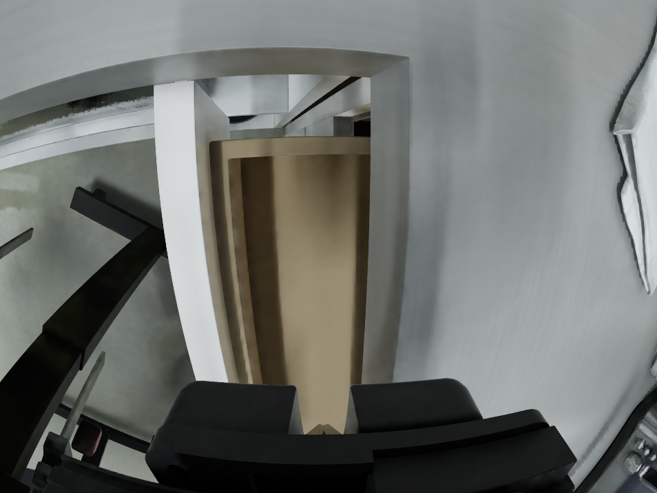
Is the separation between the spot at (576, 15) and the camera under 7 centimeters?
No
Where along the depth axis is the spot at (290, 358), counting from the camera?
Around 35.4 centimeters
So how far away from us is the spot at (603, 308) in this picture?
Around 16.0 centimeters
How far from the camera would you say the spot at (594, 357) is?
Around 17.8 centimeters
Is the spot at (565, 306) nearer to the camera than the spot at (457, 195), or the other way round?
The spot at (457, 195)
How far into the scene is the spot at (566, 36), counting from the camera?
Around 9.9 centimeters
